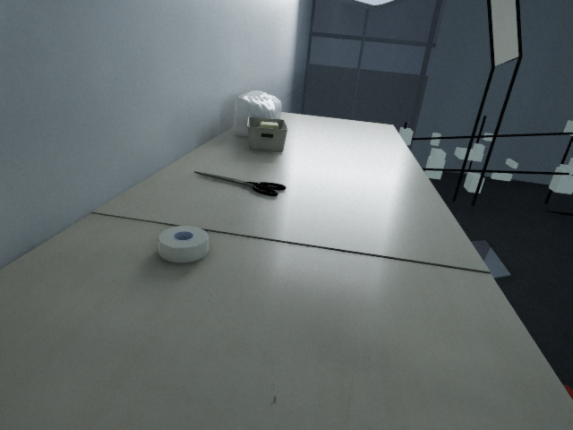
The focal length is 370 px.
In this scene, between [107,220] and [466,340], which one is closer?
[466,340]

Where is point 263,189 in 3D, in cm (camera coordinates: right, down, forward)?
(-5.2, -5.8, 83.5)

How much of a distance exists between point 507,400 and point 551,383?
6.7cm

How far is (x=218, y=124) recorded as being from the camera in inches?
51.16

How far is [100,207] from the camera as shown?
679mm

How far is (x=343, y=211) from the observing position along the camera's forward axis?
76.5cm

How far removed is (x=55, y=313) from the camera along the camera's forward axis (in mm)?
421

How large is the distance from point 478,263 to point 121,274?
556 millimetres

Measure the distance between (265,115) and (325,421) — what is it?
112.3cm

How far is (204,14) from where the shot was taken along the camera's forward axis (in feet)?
3.40

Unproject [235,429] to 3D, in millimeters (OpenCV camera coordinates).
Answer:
(-43, 182, 313)

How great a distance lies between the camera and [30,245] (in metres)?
0.53

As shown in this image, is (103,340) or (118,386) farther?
(103,340)

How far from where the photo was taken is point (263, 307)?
18.23 inches

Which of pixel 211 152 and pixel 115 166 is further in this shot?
pixel 211 152

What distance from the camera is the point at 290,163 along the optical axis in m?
1.06

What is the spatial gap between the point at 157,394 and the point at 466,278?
18.42 inches
